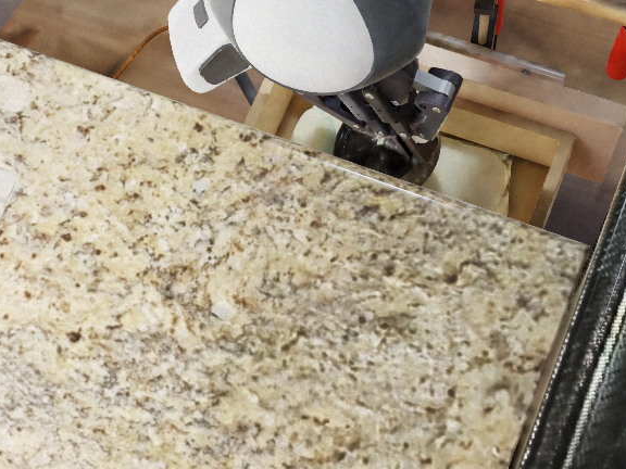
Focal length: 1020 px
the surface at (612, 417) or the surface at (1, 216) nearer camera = surface at (612, 417)
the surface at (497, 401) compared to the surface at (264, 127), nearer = surface at (497, 401)
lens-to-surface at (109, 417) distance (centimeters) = 67.8
